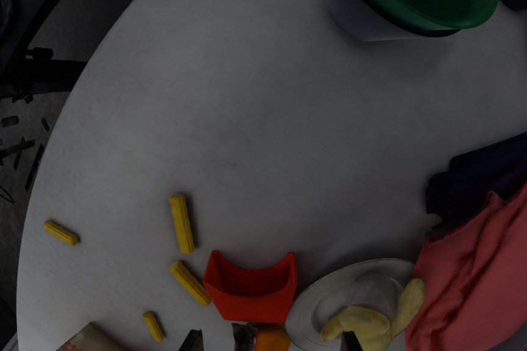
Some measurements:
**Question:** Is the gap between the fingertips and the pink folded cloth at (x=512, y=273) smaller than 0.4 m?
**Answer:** Yes

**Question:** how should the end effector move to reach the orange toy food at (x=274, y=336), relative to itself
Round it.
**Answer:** Right 0.00 m / down 0.05 m / forward 0.06 m

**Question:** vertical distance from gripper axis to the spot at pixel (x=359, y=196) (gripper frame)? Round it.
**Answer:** Up 0.09 m

